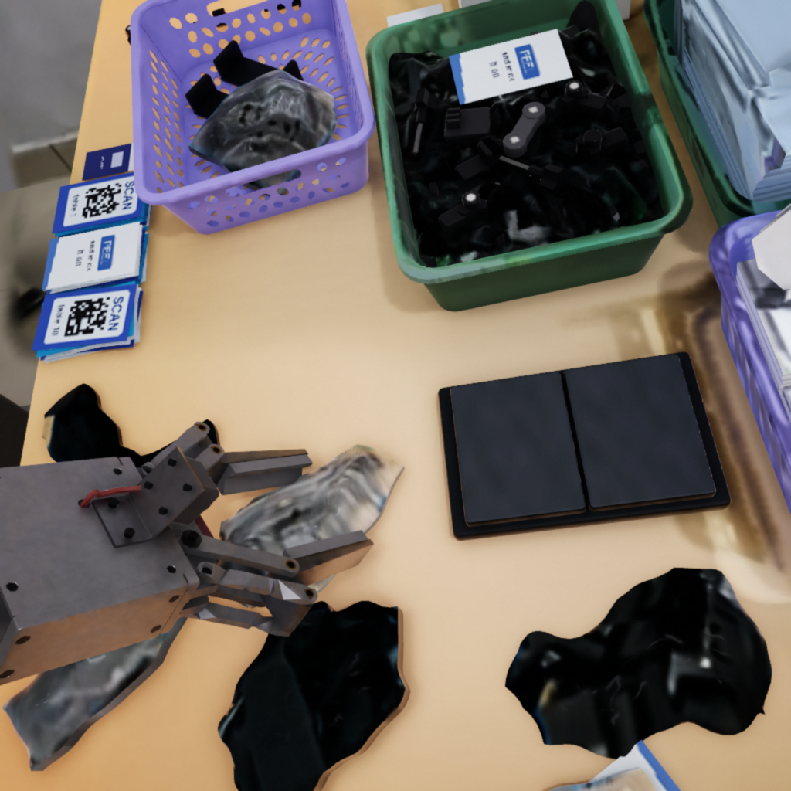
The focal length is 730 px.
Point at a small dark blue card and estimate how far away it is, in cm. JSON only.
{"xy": [123, 161], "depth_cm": 64.3}
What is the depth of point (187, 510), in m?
0.341
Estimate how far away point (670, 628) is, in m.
0.381
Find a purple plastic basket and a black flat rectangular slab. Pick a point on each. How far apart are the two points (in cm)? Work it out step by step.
Purple plastic basket: pixel (176, 43), depth ~ 66.0 cm
Black flat rectangular slab: pixel (500, 478), depth ~ 43.1 cm
Offset in the image plane ~ 44.8 cm
Depth offset = 66.0 - 43.1 = 22.9 cm
Straight-line distance = sqrt(offset in the image plane**2 + depth offset**2) = sqrt(44.8**2 + 22.9**2) = 50.3 cm
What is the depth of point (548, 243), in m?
0.456
